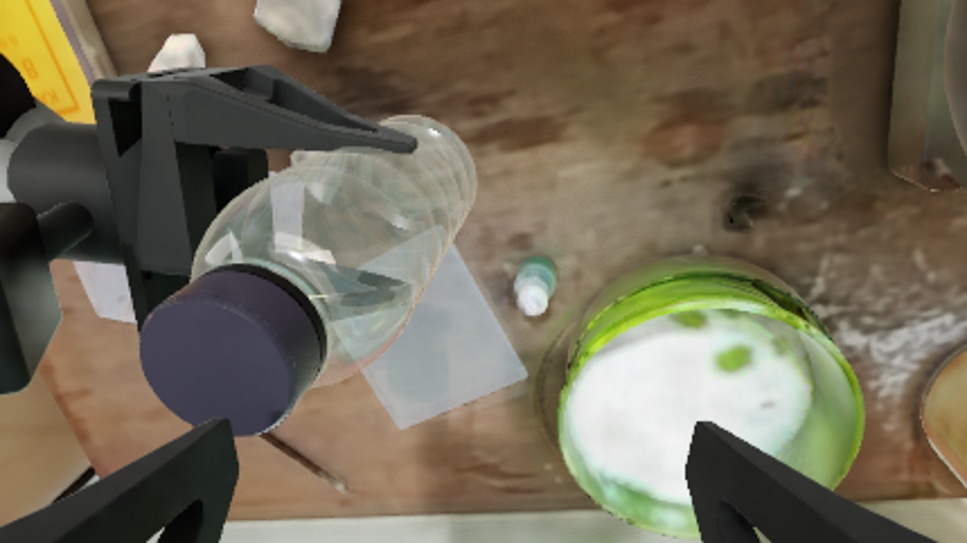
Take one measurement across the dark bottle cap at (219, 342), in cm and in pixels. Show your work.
Physical span ~ 3.7 cm
Opposite edges: (172, 295), (290, 413)
Span in pixels = sqrt((290 - 172)**2 + (413 - 295)**2) = 167 px
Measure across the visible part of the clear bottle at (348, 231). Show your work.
Physical span ~ 5.7 cm
Opposite edges: (280, 171), (422, 295)
Span in pixels = sqrt((422 - 280)**2 + (295 - 171)**2) = 189 px
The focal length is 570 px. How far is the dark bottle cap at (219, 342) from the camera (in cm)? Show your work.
Distance = focal length * physical span / span in pixels = 570 * 3.7 / 167 = 12.6 cm
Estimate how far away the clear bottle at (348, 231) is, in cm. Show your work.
Distance = focal length * physical span / span in pixels = 570 * 5.7 / 189 = 17.2 cm
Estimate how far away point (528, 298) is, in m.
0.314
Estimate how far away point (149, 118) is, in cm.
18.9
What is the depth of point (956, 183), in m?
0.269
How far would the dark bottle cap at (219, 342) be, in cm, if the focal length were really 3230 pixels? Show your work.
Distance = focal length * physical span / span in pixels = 3230 * 3.7 / 167 = 71.6 cm
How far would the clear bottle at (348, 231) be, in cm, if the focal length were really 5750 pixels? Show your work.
Distance = focal length * physical span / span in pixels = 5750 * 5.7 / 189 = 173.4 cm
